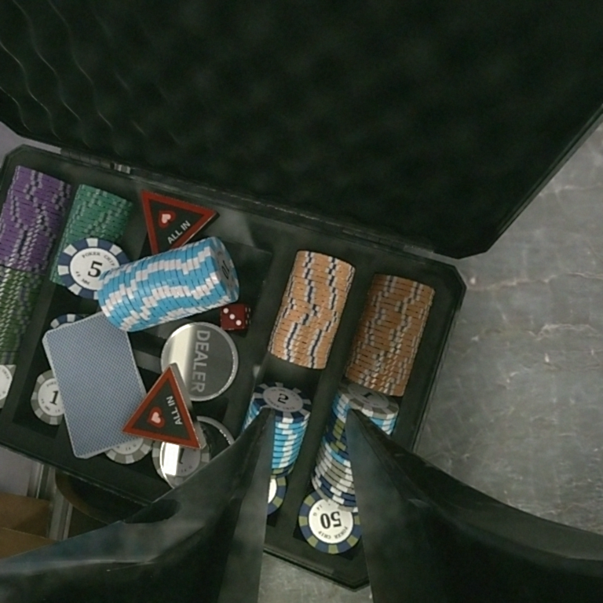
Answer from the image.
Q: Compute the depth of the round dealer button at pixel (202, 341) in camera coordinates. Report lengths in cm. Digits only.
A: 18.2
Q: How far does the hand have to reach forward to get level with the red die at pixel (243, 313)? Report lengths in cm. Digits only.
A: 6.9
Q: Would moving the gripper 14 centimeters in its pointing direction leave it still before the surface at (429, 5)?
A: No
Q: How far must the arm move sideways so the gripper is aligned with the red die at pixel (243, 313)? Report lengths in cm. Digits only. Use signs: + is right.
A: -4.1
